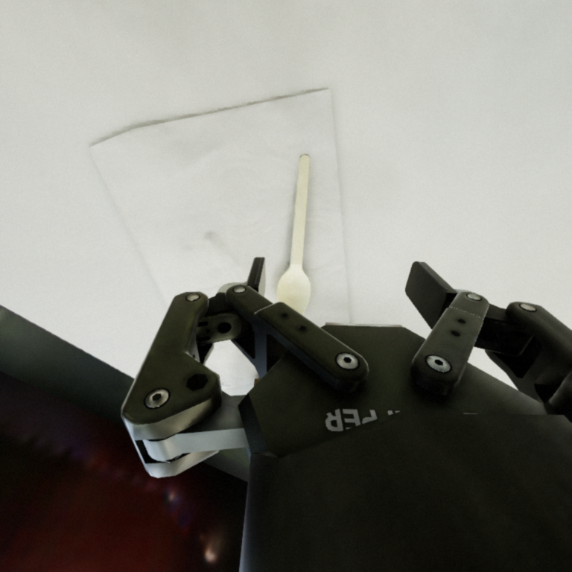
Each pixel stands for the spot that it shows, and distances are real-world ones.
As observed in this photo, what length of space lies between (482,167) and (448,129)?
4.5 cm

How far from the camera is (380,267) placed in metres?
0.255

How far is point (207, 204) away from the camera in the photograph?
0.214 m

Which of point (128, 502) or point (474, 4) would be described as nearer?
point (474, 4)

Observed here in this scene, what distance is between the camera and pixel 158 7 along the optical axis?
0.156 meters

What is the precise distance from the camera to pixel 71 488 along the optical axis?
62.2 centimetres

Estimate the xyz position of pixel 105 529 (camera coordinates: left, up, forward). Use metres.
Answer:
(0.435, -0.586, 0.632)

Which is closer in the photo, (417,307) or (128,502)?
(417,307)

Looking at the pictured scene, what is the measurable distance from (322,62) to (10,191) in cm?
25.0

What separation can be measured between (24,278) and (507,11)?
1.380 feet

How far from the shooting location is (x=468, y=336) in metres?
0.084

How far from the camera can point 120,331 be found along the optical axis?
0.278m

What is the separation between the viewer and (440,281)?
0.129 m

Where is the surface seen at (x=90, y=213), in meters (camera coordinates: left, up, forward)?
(0.160, 0.059, 0.214)

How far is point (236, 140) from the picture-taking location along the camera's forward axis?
0.192 m

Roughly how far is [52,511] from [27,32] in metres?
0.860

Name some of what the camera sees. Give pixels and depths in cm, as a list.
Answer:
- cream plastic spoon (296, 297): 26.0 cm

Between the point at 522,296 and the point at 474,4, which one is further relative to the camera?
the point at 522,296
